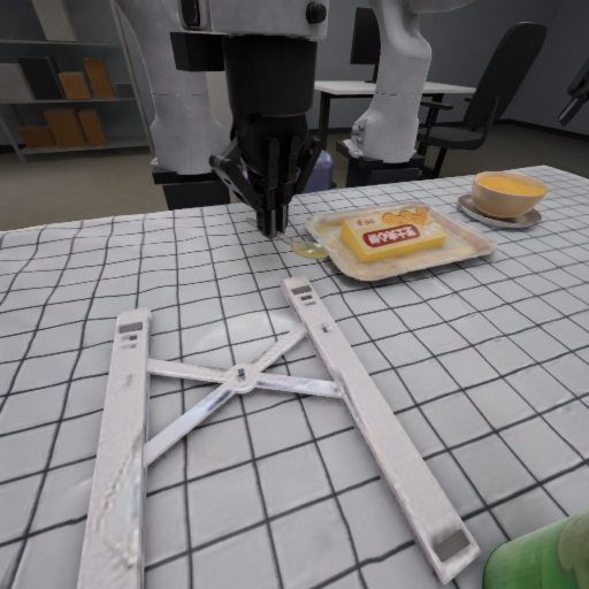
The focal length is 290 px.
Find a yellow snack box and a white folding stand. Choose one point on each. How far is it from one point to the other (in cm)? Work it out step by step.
Yellow snack box: pixel (406, 228), depth ~ 43.9 cm
White folding stand: pixel (121, 544), depth ~ 16.3 cm
Offset across the image ~ 36.2 cm
Depth offset = 43.9 - 16.3 = 27.6 cm
Total distance = sqrt(offset across the image**2 + depth offset**2) = sqrt(36.2**2 + 27.6**2) = 45.5 cm
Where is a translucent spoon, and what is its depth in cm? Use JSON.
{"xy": [315, 253], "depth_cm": 30.7}
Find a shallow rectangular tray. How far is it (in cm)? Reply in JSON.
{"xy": [466, 235], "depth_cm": 46.1}
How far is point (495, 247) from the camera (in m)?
0.42
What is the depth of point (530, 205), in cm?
48.5
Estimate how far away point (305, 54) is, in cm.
21.4
